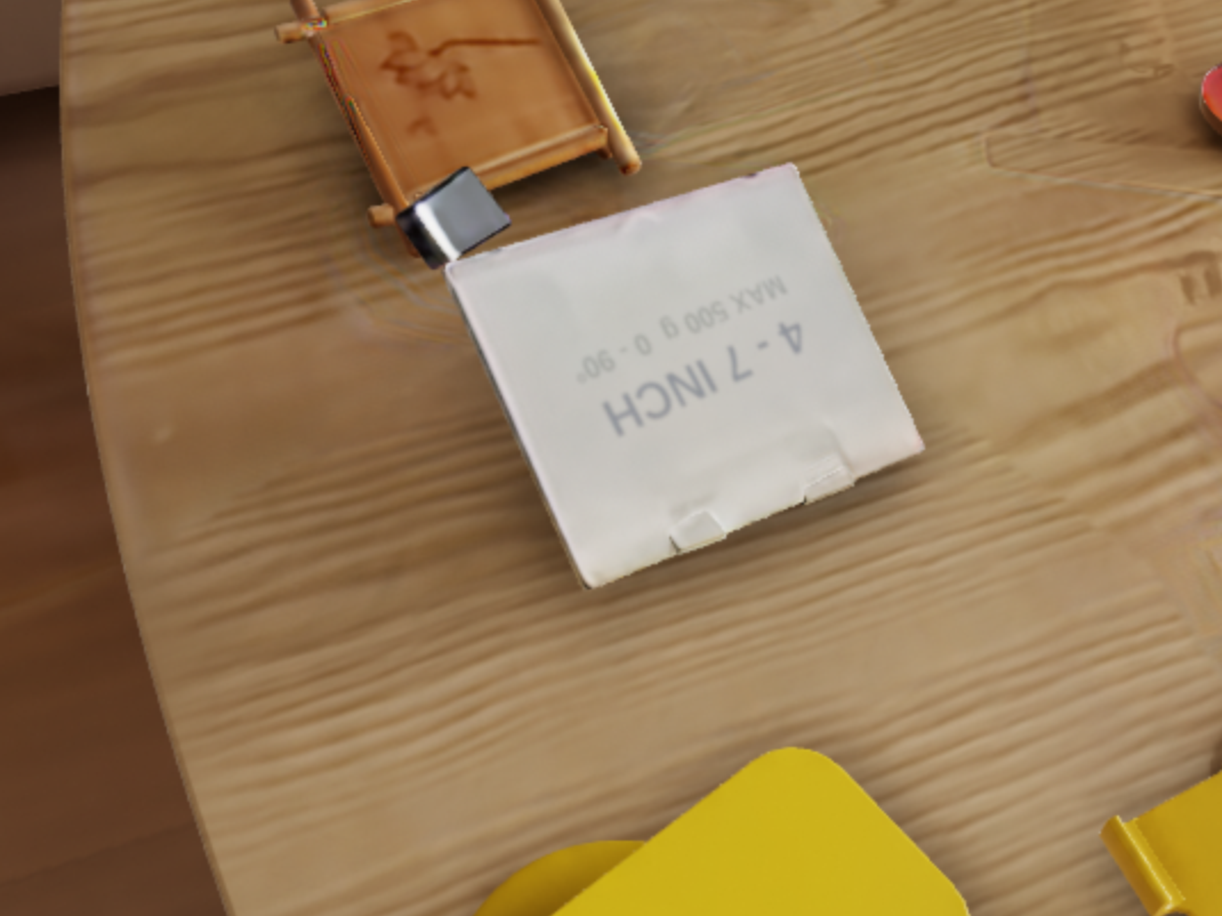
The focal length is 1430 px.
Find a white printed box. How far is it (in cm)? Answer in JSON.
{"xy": [670, 419], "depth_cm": 32.4}
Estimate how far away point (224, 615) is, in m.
0.328
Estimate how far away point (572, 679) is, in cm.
32.6
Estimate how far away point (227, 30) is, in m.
0.436
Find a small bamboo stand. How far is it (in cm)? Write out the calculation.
Pixel: (391, 74)
Edge pixels: (349, 127), (580, 45)
Size in the image = √((580 - 349)² + (127 - 45)²) = 245 px
Actual size ≈ 7.0 cm
Depth = focal length × actual size / size in the image = 1430 × 7.0 / 245 = 40.9 cm
